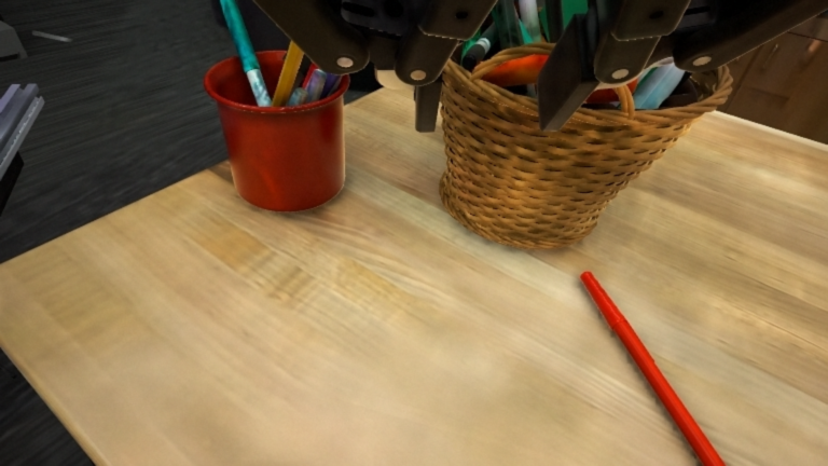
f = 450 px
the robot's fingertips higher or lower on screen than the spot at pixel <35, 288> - higher
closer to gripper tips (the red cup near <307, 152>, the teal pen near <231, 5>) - the red cup
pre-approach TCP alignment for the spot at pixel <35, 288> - left by 230 mm, down by 57 mm
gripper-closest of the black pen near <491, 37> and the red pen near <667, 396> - the black pen
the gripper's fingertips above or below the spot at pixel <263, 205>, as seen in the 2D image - above
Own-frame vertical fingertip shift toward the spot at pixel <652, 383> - down
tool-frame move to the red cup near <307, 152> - left by 88 mm, up by 30 mm, forward by 120 mm
